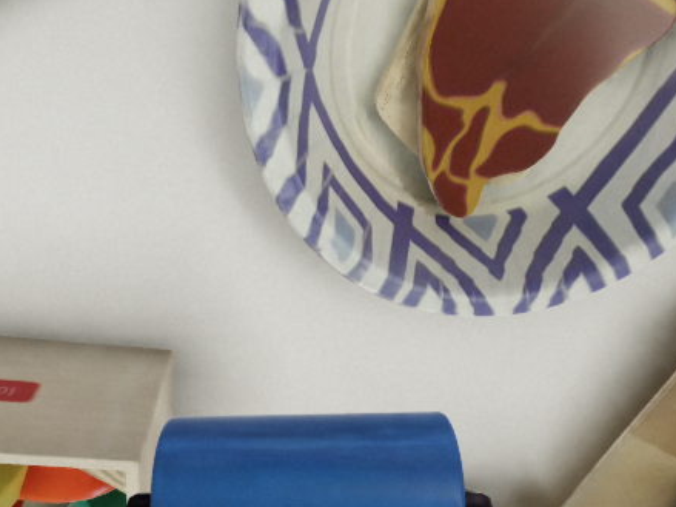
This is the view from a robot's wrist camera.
### Which way to the small wooden box at (113,433) from the tool tip, left or right?
a: right
b: left
b

### fingertips to the small wooden box at (113,433), forward component along the gripper's axis only?
a: 4.8 centimetres
b: 1.1 centimetres
c: 2.3 centimetres
d: 0.5 centimetres
a

